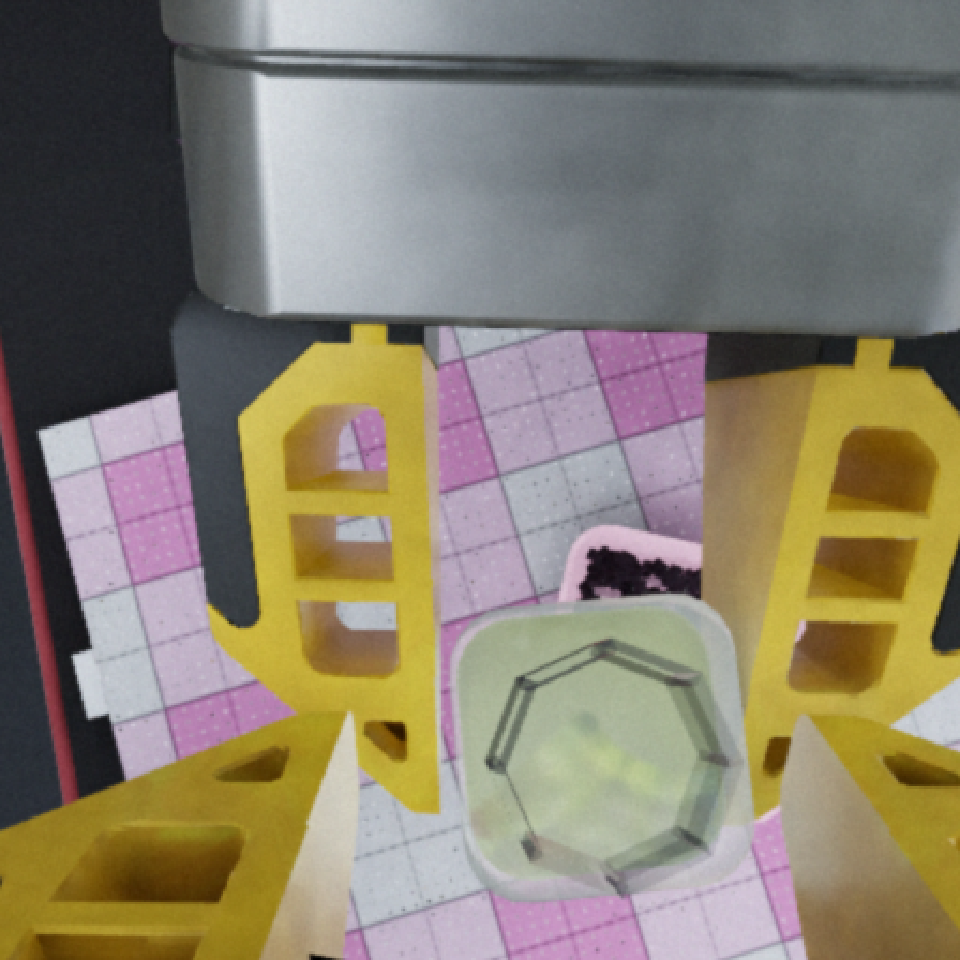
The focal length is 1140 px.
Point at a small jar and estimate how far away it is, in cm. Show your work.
Position in the image: (583, 708)
Opposite edges: (456, 762), (745, 737)
Size in the image = √((745 − 456)² + (762 − 737)²) = 290 px
Physical size ≈ 3.2 cm
Depth = focal length × physical size ÷ size in the image = 1140 × 3.2 ÷ 290 = 12.6 cm
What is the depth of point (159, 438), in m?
0.245
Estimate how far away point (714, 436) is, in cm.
16.3
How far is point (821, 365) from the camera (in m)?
0.116
